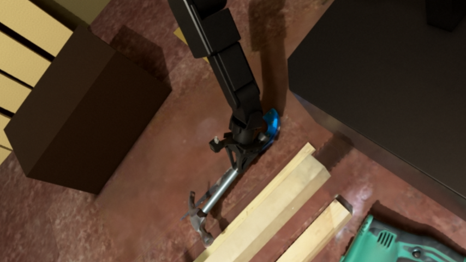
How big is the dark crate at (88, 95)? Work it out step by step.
Actual size: about 53.5 cm
Edges: (37, 180), (125, 56)
Size in pixels = sqrt((125 - 37)^2 + (180 - 56)^2) = 152 px
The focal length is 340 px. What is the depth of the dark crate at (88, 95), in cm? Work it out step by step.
Depth = focal length * actual size / size in pixels = 340 * 53.5 / 152 = 119.7 cm
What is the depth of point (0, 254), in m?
1.586
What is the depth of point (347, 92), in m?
0.723
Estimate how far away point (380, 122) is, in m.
0.665
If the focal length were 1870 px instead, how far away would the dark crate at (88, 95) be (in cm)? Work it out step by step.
Depth = focal length * actual size / size in pixels = 1870 * 53.5 / 152 = 658.2 cm
